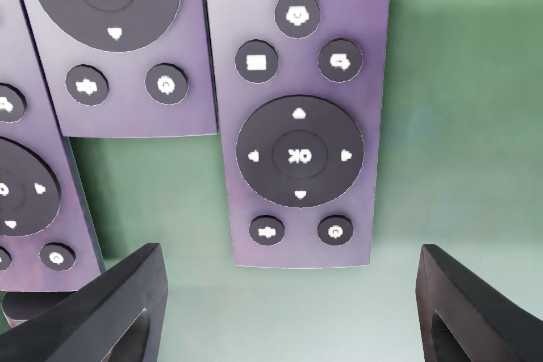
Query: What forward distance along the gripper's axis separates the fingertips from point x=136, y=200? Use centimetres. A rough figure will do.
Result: Approx. 5 cm.
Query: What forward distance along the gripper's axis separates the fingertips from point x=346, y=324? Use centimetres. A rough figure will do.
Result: Approx. 5 cm.
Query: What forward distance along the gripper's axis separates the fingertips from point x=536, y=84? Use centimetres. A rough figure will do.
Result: Approx. 5 cm.
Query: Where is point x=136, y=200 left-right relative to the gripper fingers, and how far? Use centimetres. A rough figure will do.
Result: That's 5 cm to the left.
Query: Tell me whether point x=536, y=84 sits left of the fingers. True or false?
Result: false
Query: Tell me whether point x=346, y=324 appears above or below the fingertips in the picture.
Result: In the picture, point x=346, y=324 is below the fingertips.
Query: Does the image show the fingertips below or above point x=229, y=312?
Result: In the image, the fingertips are above point x=229, y=312.
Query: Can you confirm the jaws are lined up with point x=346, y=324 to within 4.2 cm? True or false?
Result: false
